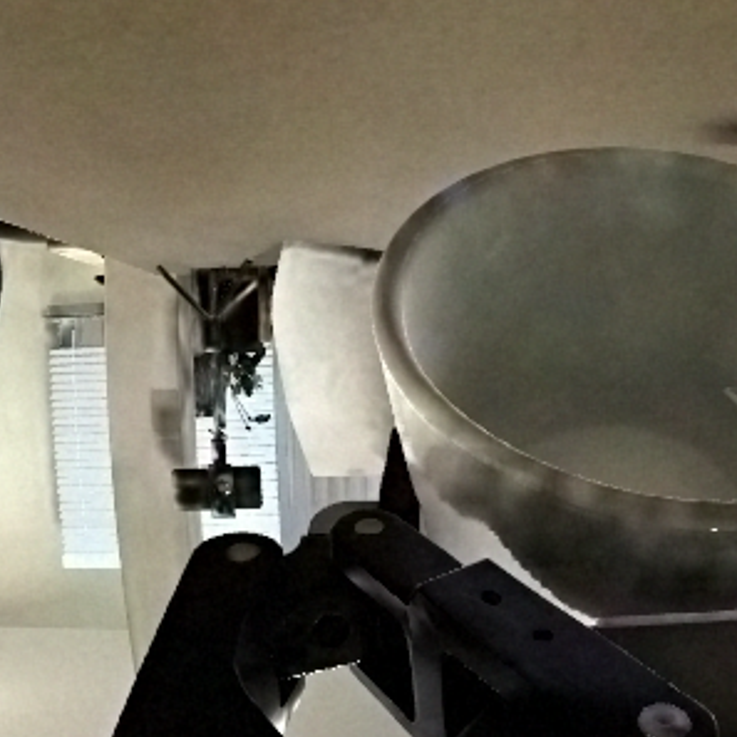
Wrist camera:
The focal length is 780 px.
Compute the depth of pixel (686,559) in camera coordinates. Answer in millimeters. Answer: Approximately 83mm
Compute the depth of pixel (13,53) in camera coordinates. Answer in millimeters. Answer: Approximately 300mm
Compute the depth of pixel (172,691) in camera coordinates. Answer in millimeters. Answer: Approximately 82mm
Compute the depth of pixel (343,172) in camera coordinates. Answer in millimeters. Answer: Approximately 583mm
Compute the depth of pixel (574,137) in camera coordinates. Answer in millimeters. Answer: Approximately 470mm
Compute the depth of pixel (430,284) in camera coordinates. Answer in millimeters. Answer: Approximately 134mm
